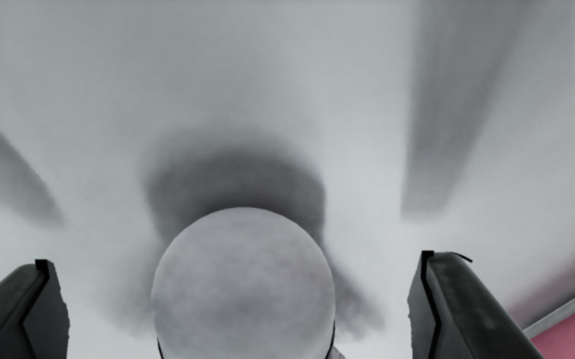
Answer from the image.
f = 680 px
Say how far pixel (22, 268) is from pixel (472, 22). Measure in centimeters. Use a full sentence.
The distance separating pixel (22, 268) and pixel (472, 22) is roughly 7 centimeters.

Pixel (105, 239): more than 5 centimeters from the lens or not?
Yes.

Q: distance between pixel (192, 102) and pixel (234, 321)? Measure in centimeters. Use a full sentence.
Measured in 3D, the distance from pixel (192, 102) to pixel (234, 321) is 3 centimeters.

